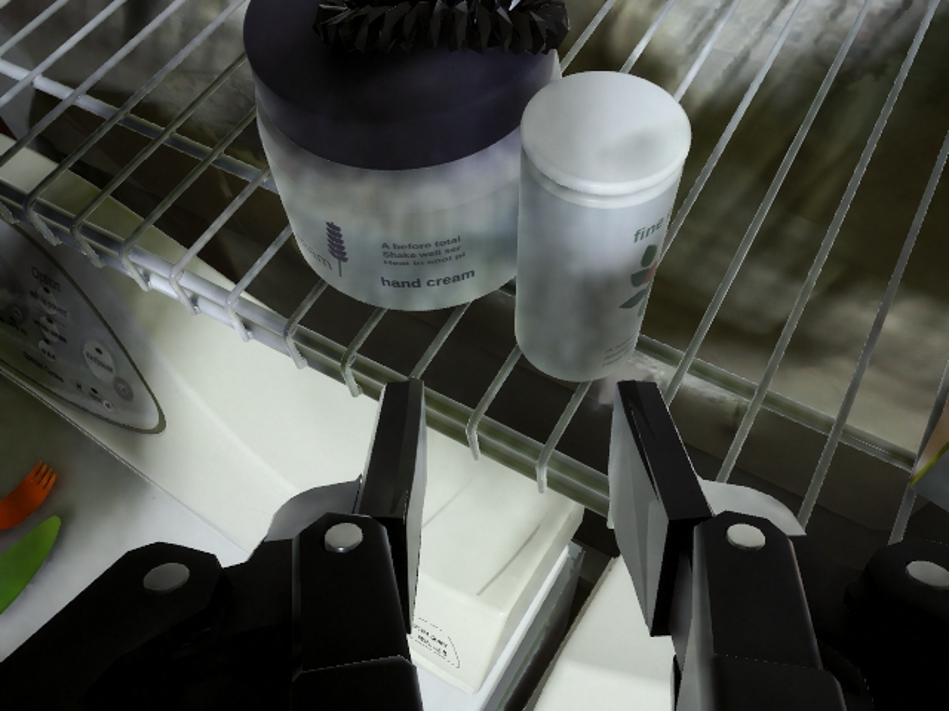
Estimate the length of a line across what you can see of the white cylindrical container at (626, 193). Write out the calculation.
Physical size ≈ 3.9 cm
Opposite edges: (517, 224), (666, 228)
Size in the image = √((666 − 517)² + (228 − 224)²) = 149 px
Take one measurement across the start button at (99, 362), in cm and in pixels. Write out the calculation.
Physical size ≈ 3.0 cm
Opposite edges: (89, 340), (109, 381)
Size in the image = √((109 − 89)² + (381 − 340)²) = 46 px
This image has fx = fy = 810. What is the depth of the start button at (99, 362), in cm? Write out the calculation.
Distance = focal length × physical size / size in the image = 810 × 3.0 / 46 = 52.8 cm
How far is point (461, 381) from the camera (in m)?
1.08
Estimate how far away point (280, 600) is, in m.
0.09
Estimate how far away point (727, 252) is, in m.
0.62
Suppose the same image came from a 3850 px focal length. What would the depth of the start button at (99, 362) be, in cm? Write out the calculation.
Distance = focal length × physical size / size in the image = 3850 × 3.0 / 46 = 251.1 cm
